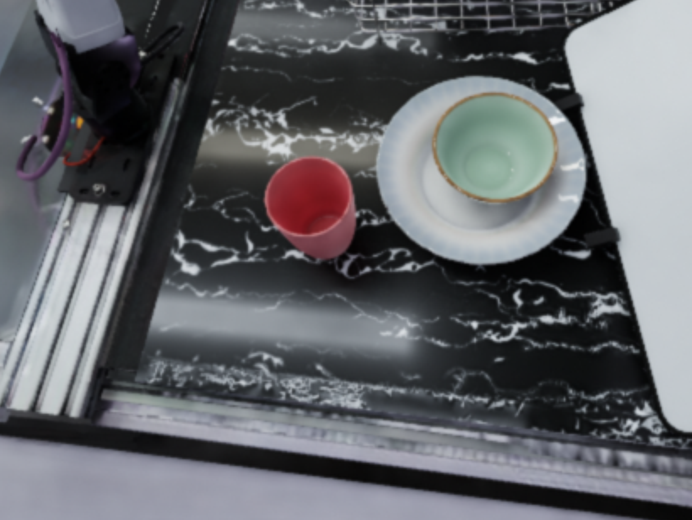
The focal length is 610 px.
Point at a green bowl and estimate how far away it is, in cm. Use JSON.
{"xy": [520, 137], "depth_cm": 63.5}
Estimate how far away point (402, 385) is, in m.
0.575
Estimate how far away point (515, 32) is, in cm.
72.7
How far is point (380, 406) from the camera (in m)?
0.569
